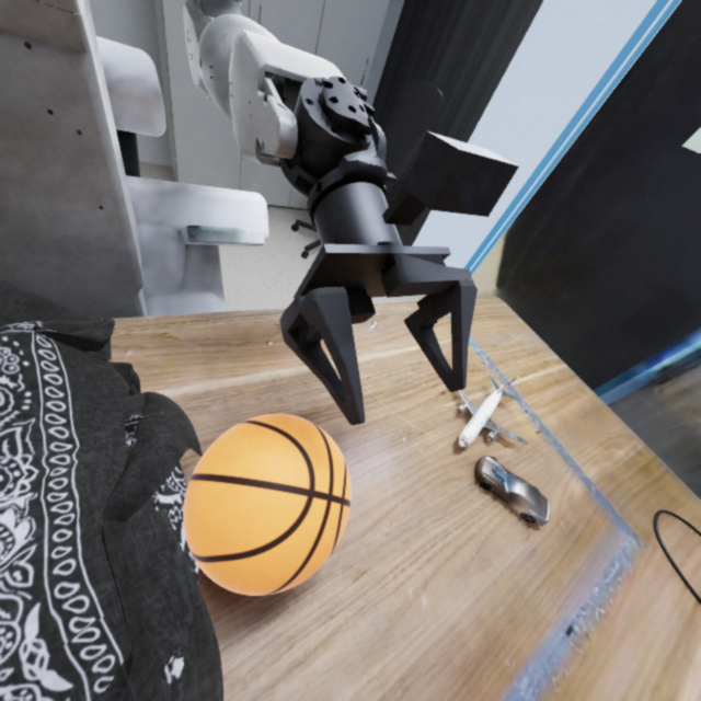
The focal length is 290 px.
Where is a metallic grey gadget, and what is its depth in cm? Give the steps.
Pixel: (530, 498)
Endpoints: (504, 501), (522, 478)
Span in the image = sqrt((522 - 504)^2 + (501 - 478)^2) = 29 px
True span: about 3.4 cm
Distance from the camera = focal length * true span / span in the image = 290 * 3.4 / 29 = 34.0 cm
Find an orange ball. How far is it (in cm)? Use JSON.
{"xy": [259, 482], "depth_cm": 16.6}
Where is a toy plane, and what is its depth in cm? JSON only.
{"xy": [469, 432], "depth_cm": 36.2}
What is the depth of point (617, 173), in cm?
130.1
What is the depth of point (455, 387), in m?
0.219
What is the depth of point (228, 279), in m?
1.696
